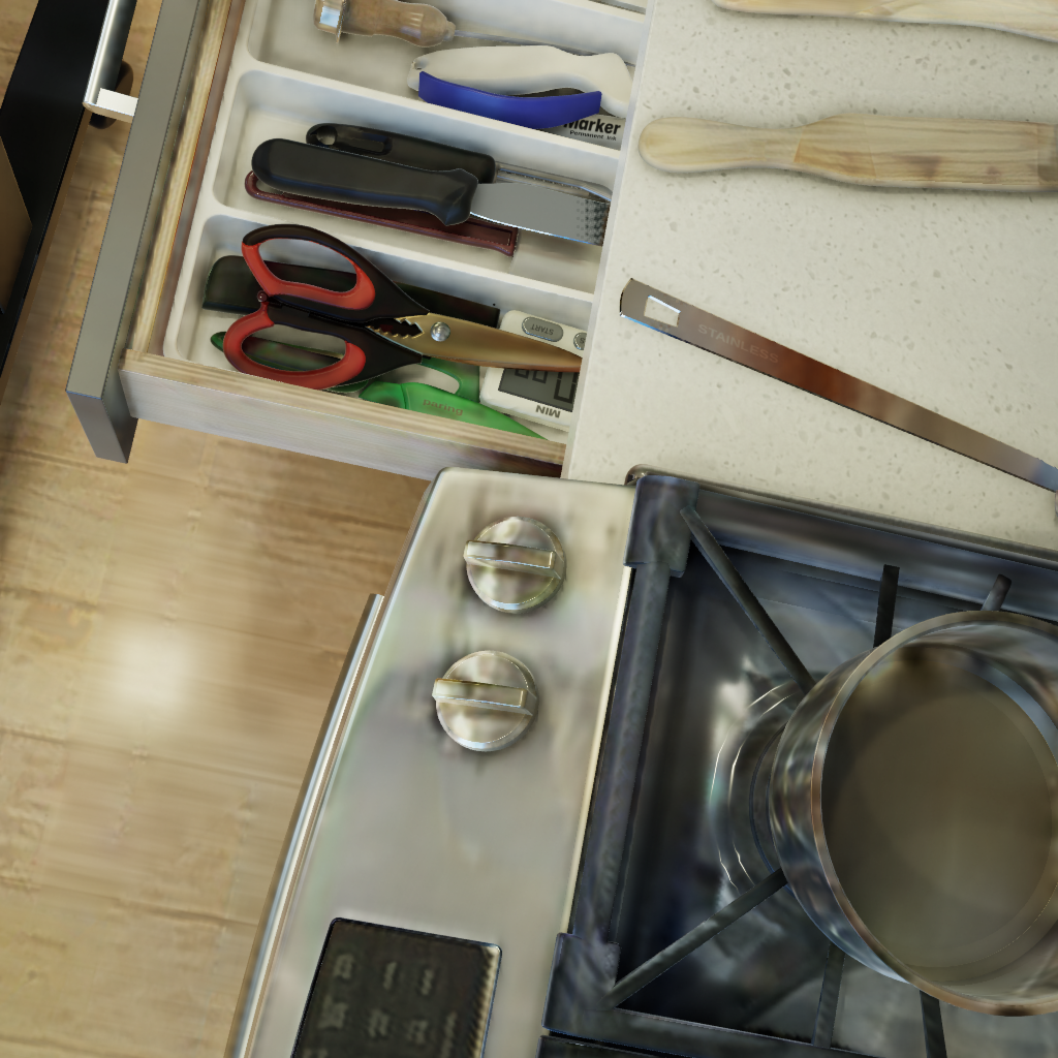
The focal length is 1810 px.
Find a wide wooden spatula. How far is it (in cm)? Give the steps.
Location: (950, 152)
Edge pixels: (847, 182), (850, 112)
Size in the image = sqrt((850 - 847)^2 + (182 - 112)^2) = 70 px
Real size ≈ 3.9 cm
Depth = focal length * real size / size in the image = 1810 * 3.9 / 70 = 100.8 cm
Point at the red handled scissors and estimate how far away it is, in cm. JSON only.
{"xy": [359, 359], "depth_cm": 105.0}
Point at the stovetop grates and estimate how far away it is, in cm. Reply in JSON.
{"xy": [938, 571], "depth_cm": 89.3}
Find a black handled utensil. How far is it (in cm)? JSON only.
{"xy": [533, 213], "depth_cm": 107.2}
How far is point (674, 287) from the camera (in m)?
0.949
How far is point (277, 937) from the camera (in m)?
0.895
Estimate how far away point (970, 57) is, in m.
0.999
